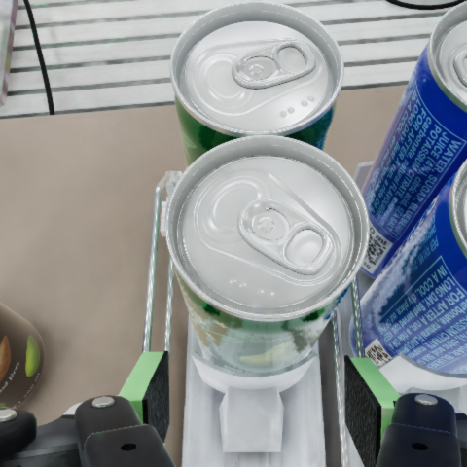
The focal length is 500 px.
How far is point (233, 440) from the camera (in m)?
0.216
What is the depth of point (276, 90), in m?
0.148
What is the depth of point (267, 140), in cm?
13.8
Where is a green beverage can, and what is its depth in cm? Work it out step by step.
Pixel: (266, 286)
Opposite edges: (178, 280), (368, 217)
Size in the image = √((368 − 178)² + (280 − 217)²) = 200 px
True size ≈ 5.1 cm
Depth = focal length × true size ÷ size in the image = 500 × 5.1 ÷ 200 = 12.8 cm
